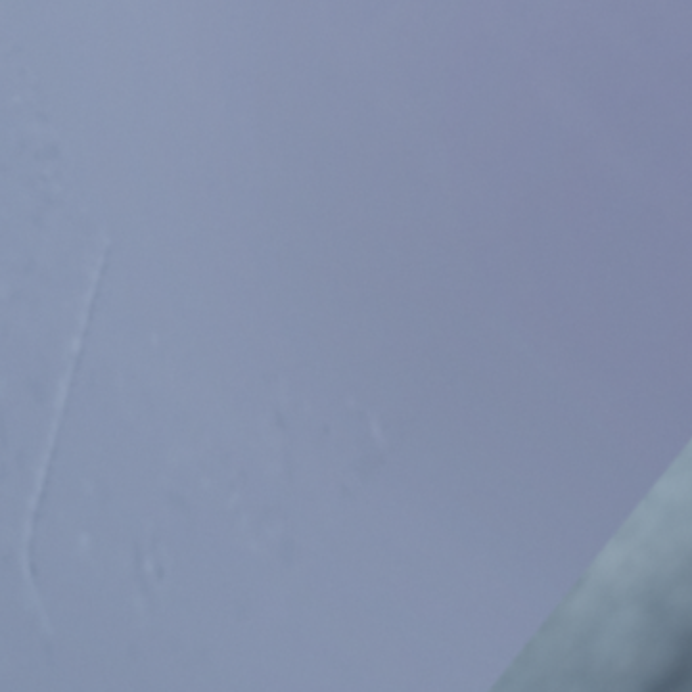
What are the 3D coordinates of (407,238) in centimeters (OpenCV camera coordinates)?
(1.2, -2.2, 41.1)

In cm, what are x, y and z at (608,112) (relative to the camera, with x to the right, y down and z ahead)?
(5.6, -5.0, 43.1)

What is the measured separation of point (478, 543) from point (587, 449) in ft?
0.10

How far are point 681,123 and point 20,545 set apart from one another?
0.17 meters

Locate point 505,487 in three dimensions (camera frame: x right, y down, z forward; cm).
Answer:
(3.2, 2.9, 41.7)

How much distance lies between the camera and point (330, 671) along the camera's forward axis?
1.312 ft

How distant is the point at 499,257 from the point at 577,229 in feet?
0.07

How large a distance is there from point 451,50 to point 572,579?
112mm

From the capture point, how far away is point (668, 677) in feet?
6.00

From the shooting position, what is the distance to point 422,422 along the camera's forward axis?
0.41 metres

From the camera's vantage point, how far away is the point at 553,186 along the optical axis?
0.42 meters

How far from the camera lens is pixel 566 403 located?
0.42 meters

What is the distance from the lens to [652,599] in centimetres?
196.2

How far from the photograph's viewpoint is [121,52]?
15.30 inches

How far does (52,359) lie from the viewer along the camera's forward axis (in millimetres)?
381

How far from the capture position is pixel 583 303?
1.399ft
